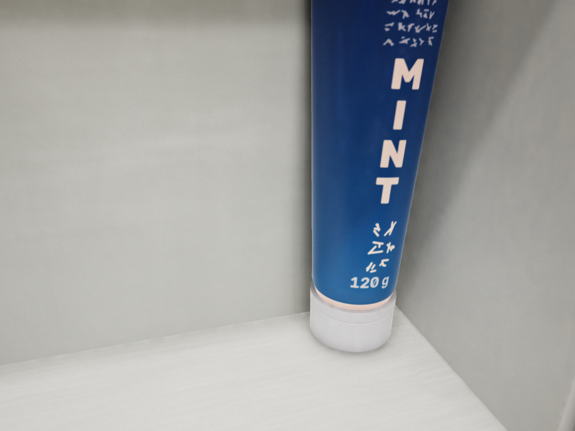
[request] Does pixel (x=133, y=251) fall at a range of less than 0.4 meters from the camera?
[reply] yes
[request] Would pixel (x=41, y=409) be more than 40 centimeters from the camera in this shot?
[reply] no
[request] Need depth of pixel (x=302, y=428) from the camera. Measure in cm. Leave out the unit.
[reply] 15.8
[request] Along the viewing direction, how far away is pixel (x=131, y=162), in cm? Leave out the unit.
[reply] 16.9
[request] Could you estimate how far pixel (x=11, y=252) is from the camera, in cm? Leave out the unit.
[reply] 16.8
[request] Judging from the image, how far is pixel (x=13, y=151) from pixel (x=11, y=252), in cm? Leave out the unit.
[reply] 3.6
